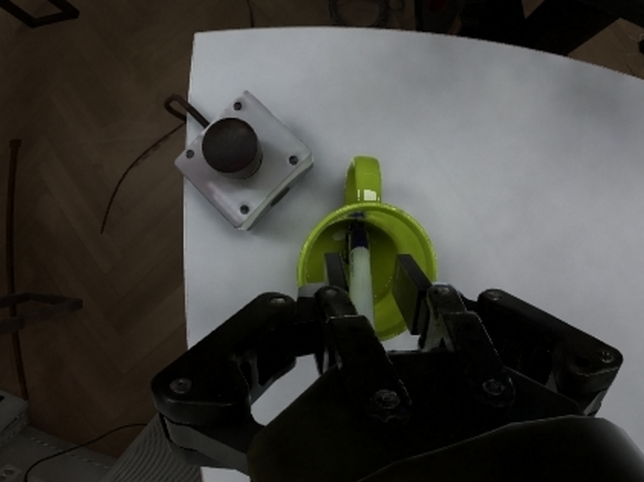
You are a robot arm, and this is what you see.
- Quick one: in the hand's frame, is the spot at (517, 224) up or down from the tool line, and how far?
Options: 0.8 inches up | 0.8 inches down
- 0.8 inches down
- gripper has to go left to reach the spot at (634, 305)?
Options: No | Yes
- No
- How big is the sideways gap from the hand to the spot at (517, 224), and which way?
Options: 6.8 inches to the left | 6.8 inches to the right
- 6.8 inches to the right
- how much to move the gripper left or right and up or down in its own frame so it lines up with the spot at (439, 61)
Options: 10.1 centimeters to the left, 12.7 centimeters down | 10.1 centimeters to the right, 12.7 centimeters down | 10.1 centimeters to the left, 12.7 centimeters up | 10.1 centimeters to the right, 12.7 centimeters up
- 10.1 centimeters to the right, 12.7 centimeters up
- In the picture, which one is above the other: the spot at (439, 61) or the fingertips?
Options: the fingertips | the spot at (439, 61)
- the spot at (439, 61)
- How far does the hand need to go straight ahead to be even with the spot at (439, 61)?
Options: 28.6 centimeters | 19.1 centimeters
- 19.1 centimeters
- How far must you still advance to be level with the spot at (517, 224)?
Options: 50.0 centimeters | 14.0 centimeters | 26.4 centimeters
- 14.0 centimeters
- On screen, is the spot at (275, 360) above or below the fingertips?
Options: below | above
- below
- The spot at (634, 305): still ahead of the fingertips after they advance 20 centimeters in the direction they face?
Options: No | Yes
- No
